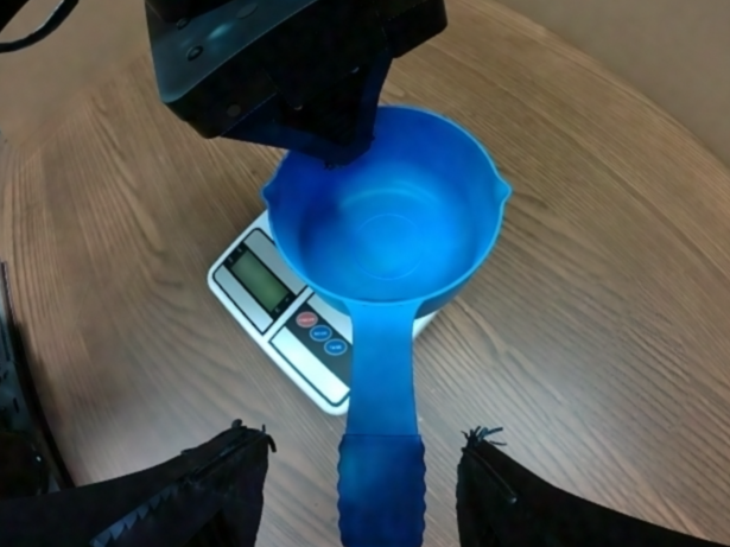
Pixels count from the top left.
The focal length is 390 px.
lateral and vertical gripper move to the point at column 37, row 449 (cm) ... 28.5 left, 13.5 down
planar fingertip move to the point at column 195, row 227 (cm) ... 17.2 left, 2.6 up
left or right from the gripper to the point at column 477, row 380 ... right
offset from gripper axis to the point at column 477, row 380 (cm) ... 6.7 right, 7.5 down
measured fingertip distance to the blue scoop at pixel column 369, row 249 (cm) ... 10.6
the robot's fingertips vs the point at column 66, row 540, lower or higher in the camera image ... higher
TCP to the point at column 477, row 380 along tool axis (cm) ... 16.3
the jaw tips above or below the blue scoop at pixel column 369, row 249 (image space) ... below
